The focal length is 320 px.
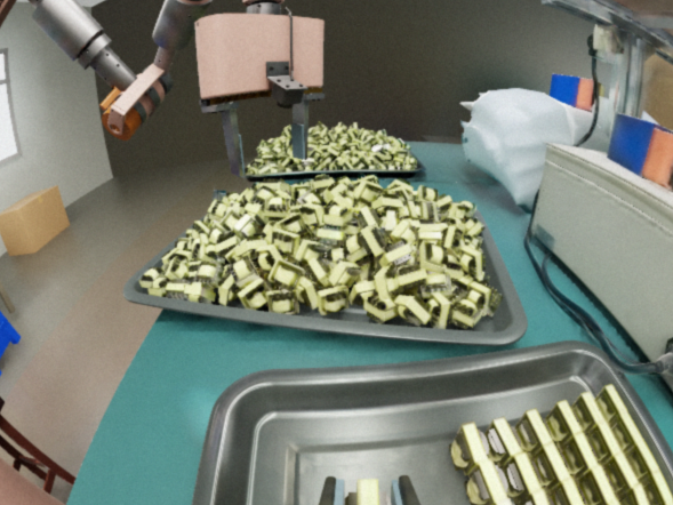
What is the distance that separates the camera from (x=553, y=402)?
17.4 cm

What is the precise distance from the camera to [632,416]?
0.434 ft

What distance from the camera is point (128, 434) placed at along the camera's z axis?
168 millimetres

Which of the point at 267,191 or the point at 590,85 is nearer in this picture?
the point at 267,191

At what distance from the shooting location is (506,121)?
0.380m

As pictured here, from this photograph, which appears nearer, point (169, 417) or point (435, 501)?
point (435, 501)

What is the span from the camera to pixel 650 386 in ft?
0.532

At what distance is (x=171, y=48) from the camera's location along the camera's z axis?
1.141 ft

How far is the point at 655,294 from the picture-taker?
17.7 centimetres

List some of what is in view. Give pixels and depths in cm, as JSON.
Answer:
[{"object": "wooden stool", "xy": [31, 449], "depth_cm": 47.8}, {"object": "component", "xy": [481, 485], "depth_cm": 12.0}]

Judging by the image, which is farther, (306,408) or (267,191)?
(267,191)

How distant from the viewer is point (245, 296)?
25.9 cm

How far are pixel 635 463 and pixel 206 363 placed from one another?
0.312 metres

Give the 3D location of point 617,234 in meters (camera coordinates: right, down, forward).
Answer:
(0.266, -0.024, 0.226)

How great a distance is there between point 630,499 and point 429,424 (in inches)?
5.54

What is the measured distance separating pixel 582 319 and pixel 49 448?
5.059 feet

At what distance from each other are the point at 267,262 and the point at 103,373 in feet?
4.340

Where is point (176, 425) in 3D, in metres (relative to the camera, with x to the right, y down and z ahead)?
(-0.111, 0.114, 0.179)
